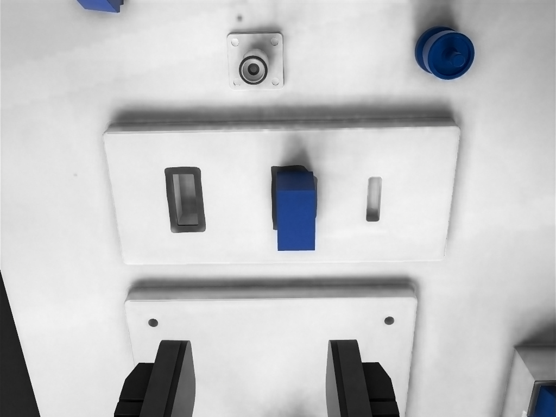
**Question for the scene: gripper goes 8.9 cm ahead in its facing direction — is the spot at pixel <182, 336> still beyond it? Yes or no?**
No.

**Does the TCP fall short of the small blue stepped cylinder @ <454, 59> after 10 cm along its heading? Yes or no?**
No.

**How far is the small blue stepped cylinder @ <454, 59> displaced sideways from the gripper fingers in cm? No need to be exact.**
Around 5 cm to the right.

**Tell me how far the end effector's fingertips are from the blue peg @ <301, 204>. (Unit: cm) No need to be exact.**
It measures 6 cm.

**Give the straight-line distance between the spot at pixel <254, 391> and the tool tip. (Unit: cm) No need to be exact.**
Looks like 9 cm.

